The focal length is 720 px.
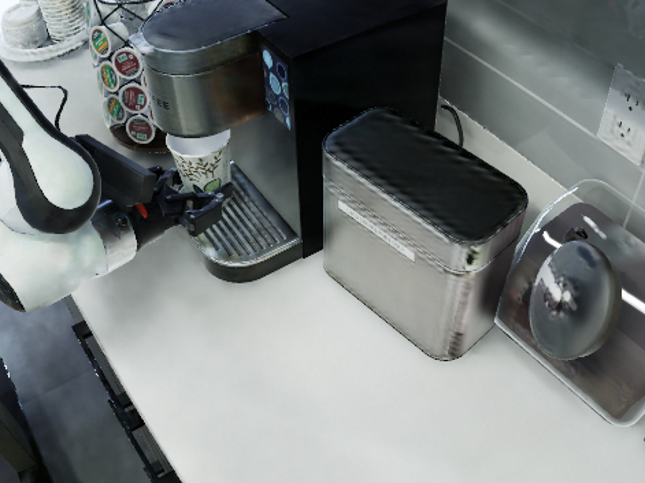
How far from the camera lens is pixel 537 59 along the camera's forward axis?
0.86 metres

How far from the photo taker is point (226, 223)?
988 millimetres

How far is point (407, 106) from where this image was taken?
91.4 cm

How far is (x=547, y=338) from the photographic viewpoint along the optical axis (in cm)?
76.6

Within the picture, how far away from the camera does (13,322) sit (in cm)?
198.7

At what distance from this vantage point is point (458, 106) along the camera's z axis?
3.429 ft

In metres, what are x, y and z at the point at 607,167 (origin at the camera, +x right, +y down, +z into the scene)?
(0.355, -0.089, 0.845)

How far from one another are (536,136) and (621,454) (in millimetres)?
429

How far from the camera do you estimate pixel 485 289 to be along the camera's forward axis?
0.80 metres

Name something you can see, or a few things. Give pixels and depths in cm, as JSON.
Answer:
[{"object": "glass container", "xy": [616, 381], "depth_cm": 74.6}, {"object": "coffee machine", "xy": [384, 32], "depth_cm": 80.6}, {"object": "silver metal bin", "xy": [407, 252], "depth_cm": 79.8}]

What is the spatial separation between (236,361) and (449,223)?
1.063ft

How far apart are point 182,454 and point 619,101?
0.65m

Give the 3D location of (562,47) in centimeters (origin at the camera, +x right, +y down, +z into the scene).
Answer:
(29.1, -23.3, 81.7)

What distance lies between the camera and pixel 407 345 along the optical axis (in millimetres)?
893
